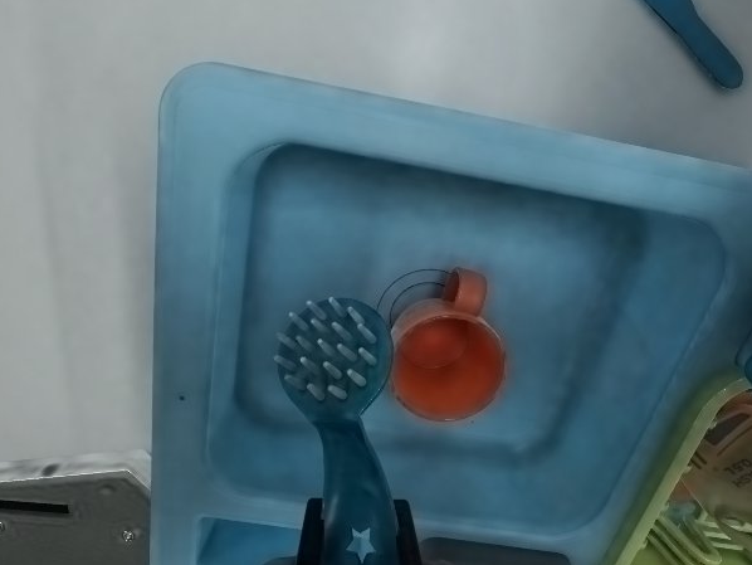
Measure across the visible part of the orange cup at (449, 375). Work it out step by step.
True span ≈ 6.2 cm
Edge pixels: (429, 299), (461, 420)
Span in pixels = sqrt((461 - 429)^2 + (420 - 299)^2) = 125 px
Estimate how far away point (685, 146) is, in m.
0.240
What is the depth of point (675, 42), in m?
0.222
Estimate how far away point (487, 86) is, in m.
0.228
